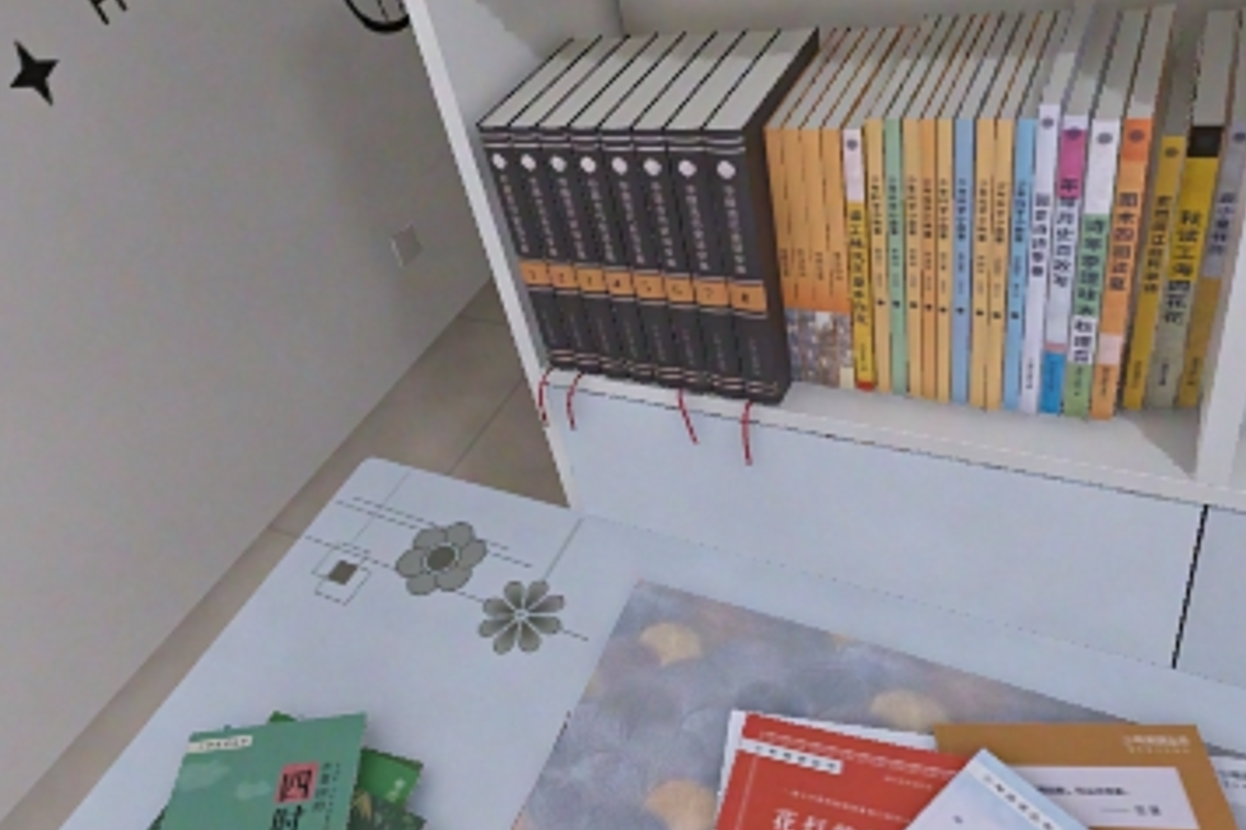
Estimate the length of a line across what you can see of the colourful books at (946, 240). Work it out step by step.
Physical size ≈ 27.8 cm
Edges: (926, 399), (977, 14)
Apparent size = √((977 − 926)² + (399 − 14)²) = 388 px
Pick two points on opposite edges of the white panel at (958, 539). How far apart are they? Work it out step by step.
Physical size ≈ 49.3 cm
Edges: (571, 462), (1186, 585)
Apparent size = √((1186 − 571)² + (585 − 462)²) = 627 px
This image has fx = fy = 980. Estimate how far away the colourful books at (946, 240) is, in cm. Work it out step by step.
Depth = focal length × physical size ÷ apparent size = 980 × 27.8 ÷ 388 = 70.2 cm
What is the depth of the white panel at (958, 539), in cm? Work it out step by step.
Depth = focal length × physical size ÷ apparent size = 980 × 49.3 ÷ 627 = 77.1 cm
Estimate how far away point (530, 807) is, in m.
0.764
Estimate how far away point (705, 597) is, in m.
0.878
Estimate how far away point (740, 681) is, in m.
0.803
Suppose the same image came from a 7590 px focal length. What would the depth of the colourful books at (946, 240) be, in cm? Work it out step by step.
Depth = focal length × physical size ÷ apparent size = 7590 × 27.8 ÷ 388 = 543.8 cm
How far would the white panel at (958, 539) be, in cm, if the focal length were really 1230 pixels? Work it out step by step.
Depth = focal length × physical size ÷ apparent size = 1230 × 49.3 ÷ 627 = 96.7 cm
